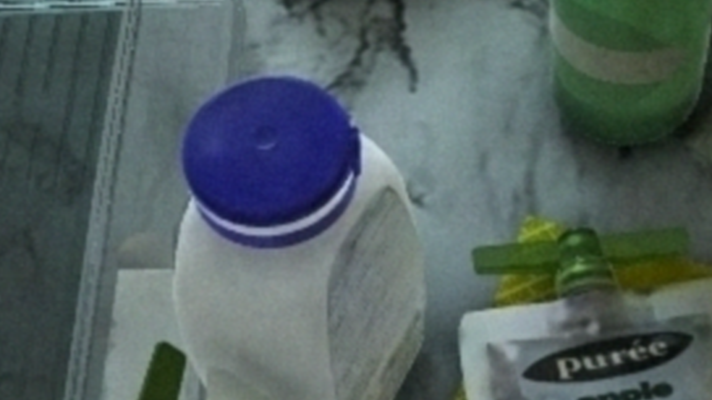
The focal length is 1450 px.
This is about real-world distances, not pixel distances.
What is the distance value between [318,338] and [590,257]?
4.48 inches

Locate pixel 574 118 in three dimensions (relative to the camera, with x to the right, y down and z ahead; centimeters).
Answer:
(7.1, -2.6, 47.0)

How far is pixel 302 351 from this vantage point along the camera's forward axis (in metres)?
0.35

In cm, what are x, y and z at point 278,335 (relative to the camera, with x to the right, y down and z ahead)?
(-1.9, 3.3, 34.7)

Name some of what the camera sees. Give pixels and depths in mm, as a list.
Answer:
- green bottle (624, 90): 443 mm

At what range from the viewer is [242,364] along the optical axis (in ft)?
1.18

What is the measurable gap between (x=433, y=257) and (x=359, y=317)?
0.09 meters

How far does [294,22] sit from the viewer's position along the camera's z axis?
51.4 cm

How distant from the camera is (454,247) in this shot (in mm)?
462

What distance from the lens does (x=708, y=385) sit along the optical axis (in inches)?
16.19

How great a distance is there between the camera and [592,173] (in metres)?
0.47

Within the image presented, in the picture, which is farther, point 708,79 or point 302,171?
point 708,79

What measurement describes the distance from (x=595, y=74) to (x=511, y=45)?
0.203 ft

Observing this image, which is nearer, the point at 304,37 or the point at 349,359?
the point at 349,359

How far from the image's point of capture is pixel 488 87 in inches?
19.33

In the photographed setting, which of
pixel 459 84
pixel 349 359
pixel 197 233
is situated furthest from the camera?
pixel 459 84

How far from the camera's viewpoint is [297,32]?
0.51 m

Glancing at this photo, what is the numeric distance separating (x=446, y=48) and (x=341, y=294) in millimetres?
171
